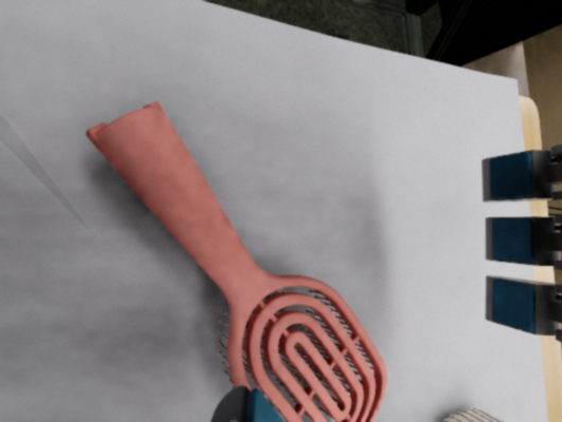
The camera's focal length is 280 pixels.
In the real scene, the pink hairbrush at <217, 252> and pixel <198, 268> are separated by 0.032m, point to point.
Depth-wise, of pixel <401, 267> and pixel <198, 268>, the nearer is pixel <198, 268>.
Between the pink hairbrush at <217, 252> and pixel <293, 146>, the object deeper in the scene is pixel <293, 146>.
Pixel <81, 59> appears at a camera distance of 0.147m.
